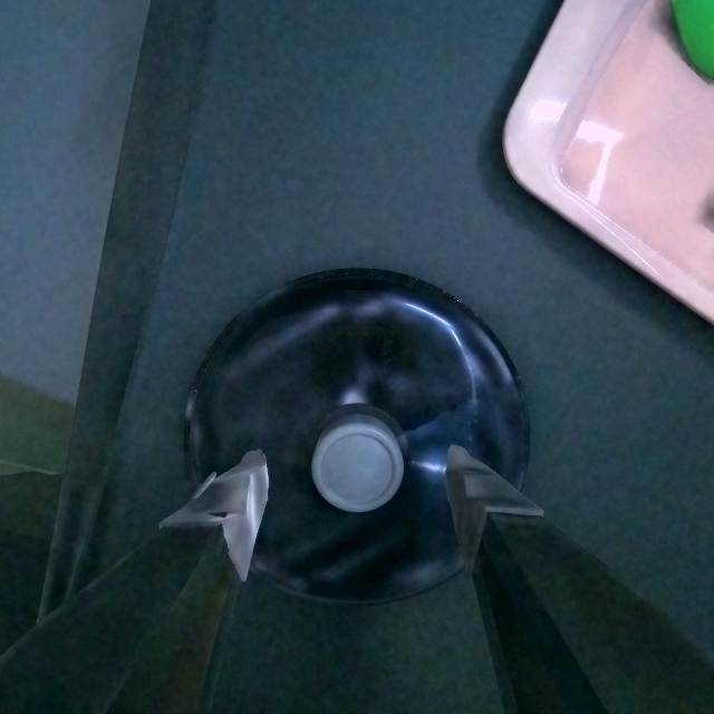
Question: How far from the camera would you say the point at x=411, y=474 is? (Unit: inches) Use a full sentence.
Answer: In camera coordinates, the point at x=411, y=474 has a depth of 5.3in.

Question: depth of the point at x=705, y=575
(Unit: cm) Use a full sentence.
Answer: The camera is separated from the point at x=705, y=575 by 15.4cm.

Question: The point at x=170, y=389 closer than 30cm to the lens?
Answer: Yep.

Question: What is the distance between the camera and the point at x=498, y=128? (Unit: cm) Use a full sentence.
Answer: Relative to the camera, the point at x=498, y=128 sits at a depth of 13.8cm.

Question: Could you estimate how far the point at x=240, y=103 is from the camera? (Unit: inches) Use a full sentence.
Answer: The depth of the point at x=240, y=103 is 5.4in.

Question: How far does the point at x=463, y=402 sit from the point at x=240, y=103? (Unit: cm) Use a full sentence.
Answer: The real-world distance between the point at x=240, y=103 and the point at x=463, y=402 is approximately 11.9cm.

